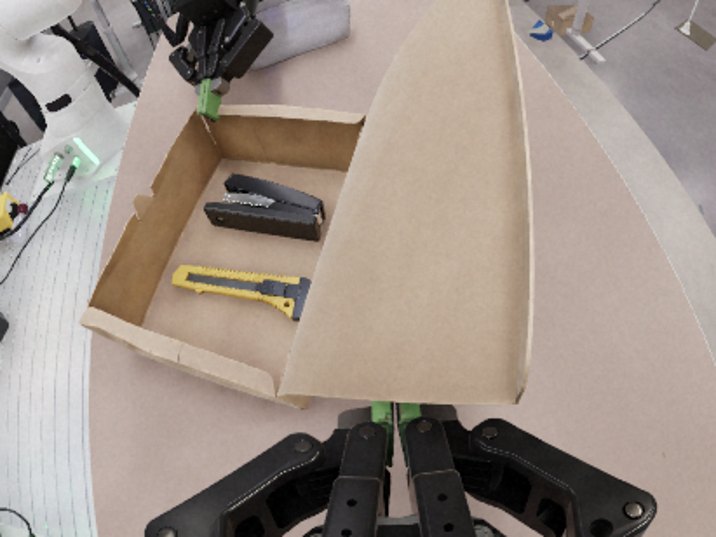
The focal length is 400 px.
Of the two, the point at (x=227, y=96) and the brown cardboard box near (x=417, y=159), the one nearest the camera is the brown cardboard box near (x=417, y=159).
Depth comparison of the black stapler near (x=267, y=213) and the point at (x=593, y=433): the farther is the black stapler near (x=267, y=213).
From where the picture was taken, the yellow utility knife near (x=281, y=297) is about 34.6 cm away.
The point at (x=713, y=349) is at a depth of 103.8 cm.
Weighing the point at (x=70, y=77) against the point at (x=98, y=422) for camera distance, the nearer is the point at (x=98, y=422).
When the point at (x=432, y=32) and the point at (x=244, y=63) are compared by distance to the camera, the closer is the point at (x=432, y=32).
